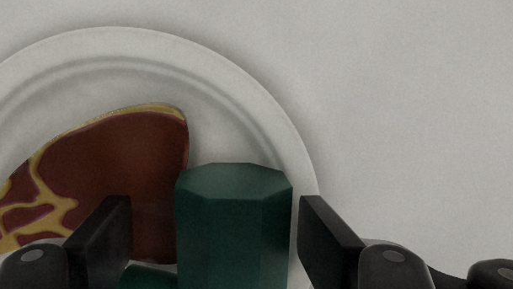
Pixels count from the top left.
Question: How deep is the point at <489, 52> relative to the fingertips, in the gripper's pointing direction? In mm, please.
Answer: 23 millimetres

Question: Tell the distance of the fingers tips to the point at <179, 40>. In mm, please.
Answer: 63 millimetres

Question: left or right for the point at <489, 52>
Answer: right

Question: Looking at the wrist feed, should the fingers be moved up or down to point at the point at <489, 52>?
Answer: up

